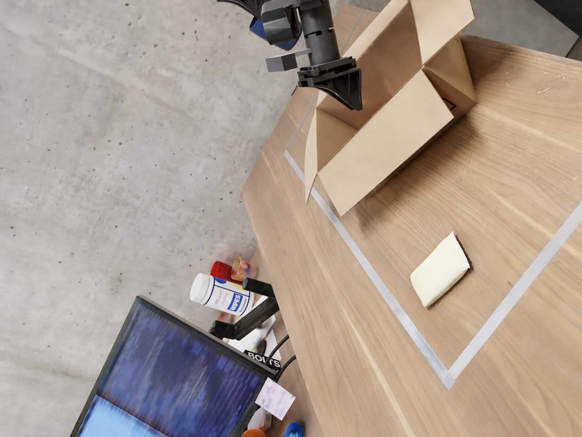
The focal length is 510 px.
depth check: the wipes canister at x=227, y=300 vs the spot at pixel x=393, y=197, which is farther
The wipes canister at x=227, y=300 is the farther one.
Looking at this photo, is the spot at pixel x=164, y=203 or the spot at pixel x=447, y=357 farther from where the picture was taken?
That's the spot at pixel x=164, y=203.
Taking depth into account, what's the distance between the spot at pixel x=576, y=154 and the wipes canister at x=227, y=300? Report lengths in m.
My estimate is 1.34 metres.
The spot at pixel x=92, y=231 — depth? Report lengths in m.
Close to 1.86 metres.
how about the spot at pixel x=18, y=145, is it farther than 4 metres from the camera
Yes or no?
No
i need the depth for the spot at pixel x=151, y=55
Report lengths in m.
Around 1.64 metres.
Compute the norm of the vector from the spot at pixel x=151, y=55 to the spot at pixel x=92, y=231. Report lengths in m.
Roughly 0.66 metres in a straight line.
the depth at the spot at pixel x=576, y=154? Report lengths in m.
Depth: 0.68 metres.
